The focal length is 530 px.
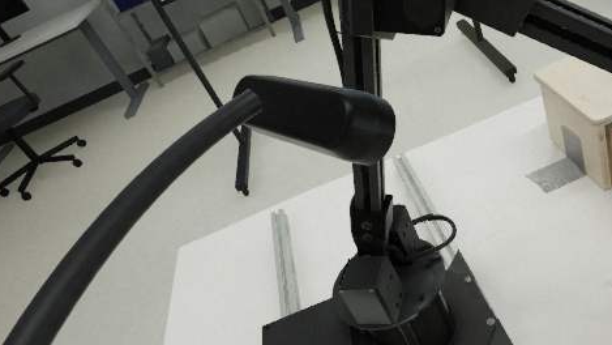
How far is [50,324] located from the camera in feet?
0.479

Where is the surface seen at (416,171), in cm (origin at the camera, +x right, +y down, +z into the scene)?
(16.9, -0.1, 79.0)

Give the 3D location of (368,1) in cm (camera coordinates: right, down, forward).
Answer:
(3.2, -8.5, 26.9)

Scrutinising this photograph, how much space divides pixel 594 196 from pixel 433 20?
1.442 ft

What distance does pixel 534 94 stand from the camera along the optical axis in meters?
2.125

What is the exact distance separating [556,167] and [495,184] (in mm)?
82

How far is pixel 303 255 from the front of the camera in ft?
2.465

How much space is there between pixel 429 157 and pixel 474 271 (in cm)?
26.0

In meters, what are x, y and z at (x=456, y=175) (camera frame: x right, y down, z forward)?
(0.216, 0.004, 0.740)

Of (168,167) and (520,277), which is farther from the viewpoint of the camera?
(520,277)

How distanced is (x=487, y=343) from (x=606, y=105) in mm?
292

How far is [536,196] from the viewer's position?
0.632 meters

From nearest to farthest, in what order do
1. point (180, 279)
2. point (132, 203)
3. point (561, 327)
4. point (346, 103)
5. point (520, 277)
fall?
point (132, 203), point (346, 103), point (561, 327), point (520, 277), point (180, 279)

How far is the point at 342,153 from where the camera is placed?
209 millimetres

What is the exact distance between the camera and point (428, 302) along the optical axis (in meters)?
0.443

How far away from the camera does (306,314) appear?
0.550 m

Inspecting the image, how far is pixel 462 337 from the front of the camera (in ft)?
1.612

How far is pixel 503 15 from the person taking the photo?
0.286 metres

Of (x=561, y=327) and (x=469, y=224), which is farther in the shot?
(x=469, y=224)

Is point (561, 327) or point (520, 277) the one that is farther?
point (520, 277)

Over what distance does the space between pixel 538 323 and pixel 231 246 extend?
499 mm

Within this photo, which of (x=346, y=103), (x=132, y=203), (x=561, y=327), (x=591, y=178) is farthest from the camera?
(x=591, y=178)

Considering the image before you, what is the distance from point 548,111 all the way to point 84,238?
2.089ft
